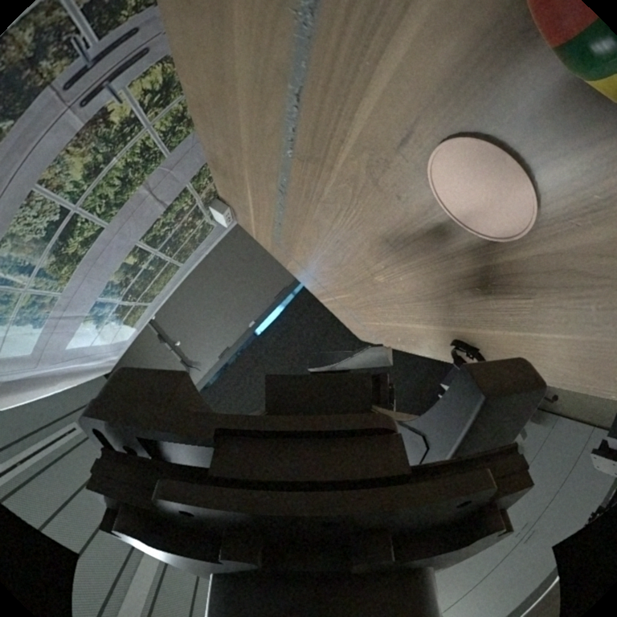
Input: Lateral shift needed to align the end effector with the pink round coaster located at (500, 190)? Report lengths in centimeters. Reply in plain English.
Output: The sideways correction needed to align the end effector with the pink round coaster located at (500, 190) is 13.1 cm to the right.
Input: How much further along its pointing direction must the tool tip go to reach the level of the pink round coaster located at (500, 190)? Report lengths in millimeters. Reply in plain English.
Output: Looking down the gripper's axis, the fingertips are behind the pink round coaster located at (500, 190) by 70 mm.
